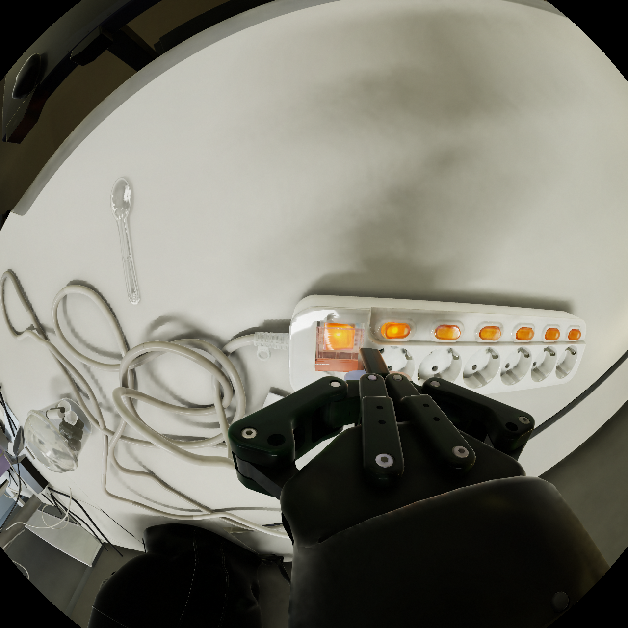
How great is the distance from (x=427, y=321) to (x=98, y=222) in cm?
30.7

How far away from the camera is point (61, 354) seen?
0.22 metres

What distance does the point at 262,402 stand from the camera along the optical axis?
245mm

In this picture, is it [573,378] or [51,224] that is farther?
[573,378]

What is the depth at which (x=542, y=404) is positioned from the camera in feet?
0.82

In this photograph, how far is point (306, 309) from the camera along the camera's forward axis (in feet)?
0.58

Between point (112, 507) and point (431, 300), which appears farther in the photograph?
point (112, 507)

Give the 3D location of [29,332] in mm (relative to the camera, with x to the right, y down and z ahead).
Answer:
(-376, 25, 211)

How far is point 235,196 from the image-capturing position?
0.624 ft

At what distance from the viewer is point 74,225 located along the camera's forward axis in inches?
7.58

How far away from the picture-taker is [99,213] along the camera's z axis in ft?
0.62

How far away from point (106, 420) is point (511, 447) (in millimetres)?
415

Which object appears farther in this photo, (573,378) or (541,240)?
(573,378)

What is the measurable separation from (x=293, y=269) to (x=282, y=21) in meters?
0.24

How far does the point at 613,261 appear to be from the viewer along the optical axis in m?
0.19

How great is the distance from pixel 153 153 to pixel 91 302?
0.17 meters

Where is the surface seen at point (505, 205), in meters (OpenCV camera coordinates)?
(0.171, -0.097, 0.185)
